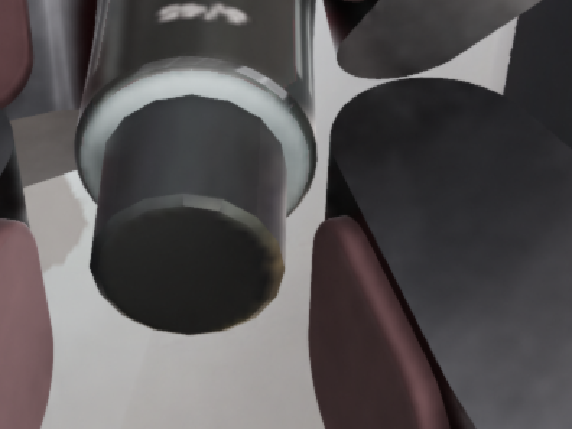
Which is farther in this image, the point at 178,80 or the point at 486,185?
the point at 178,80

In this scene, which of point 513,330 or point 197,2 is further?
point 197,2

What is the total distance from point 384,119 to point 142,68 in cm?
3.2

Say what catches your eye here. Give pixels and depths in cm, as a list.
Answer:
- black tube cap [171, 269]: 12.5 cm

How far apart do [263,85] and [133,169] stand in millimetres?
19

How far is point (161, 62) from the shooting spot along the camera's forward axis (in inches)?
5.14

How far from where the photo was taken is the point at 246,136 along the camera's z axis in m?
0.129

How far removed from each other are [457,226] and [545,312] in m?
0.012

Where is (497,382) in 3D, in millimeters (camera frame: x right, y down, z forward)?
(16, 13, 91)

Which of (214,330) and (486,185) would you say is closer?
(486,185)

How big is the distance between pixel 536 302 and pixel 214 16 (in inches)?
2.32

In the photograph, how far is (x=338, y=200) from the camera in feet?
0.364

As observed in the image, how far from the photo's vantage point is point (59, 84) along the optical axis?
164mm

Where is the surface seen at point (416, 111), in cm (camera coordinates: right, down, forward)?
(1.3, -1.0, 11.5)

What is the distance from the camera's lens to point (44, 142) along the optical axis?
0.561 ft

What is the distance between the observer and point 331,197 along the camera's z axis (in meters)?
0.113

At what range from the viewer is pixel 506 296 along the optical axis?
98 mm

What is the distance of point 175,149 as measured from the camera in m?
0.124
